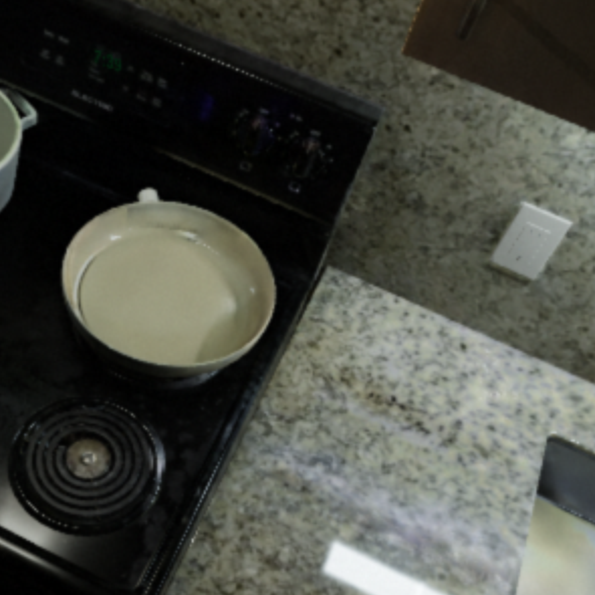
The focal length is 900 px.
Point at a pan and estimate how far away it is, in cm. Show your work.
Location: (196, 261)
Opposite edges: (66, 250), (265, 327)
Apparent size = sqrt((265 - 66)**2 + (327 - 250)**2) = 213 px
Actual size ~ 29.0 cm
Depth = focal length * actual size / apparent size = 900 * 29.0 / 213 = 122.5 cm
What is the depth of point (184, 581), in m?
1.057
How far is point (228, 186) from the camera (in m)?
1.301
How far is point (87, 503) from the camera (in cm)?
102.0
